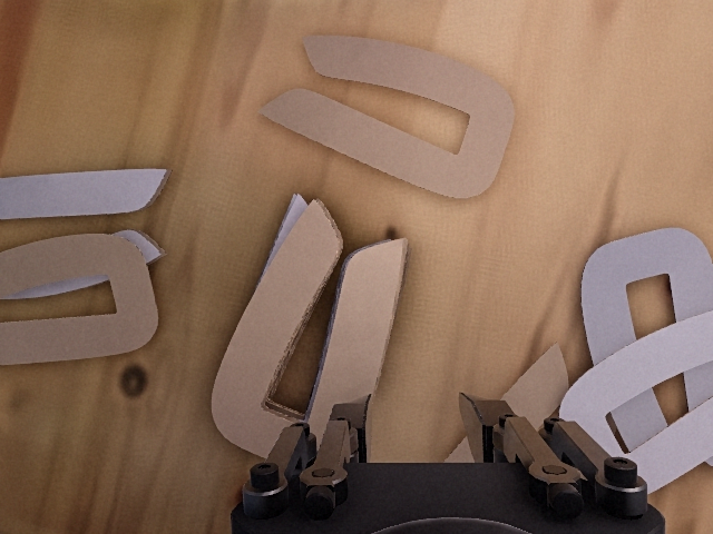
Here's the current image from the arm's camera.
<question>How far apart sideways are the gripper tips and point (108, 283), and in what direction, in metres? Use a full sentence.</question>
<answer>Measured sideways from the fingers, the position of point (108, 283) is 0.162 m left.</answer>
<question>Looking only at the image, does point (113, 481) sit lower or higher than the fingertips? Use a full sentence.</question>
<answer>In the image, point (113, 481) appears lower than the fingertips.</answer>
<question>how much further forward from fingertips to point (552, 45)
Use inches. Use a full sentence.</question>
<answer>The remaining forward travel before the fingers are even with point (552, 45) is 1.8 in.</answer>
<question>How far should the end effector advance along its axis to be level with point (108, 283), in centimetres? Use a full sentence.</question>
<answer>The along-axis distance from the fingertips to point (108, 283) works out to 4.3 cm.</answer>
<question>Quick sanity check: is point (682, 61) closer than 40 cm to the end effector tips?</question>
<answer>Yes.</answer>
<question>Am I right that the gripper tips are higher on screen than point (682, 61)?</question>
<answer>No.</answer>
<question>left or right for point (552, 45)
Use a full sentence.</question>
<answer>Relative to the end effector, point (552, 45) falls on the right.</answer>
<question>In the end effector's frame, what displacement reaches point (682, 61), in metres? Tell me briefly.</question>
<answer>Move 0.132 m right, 0.158 m up and 0.044 m forward.</answer>
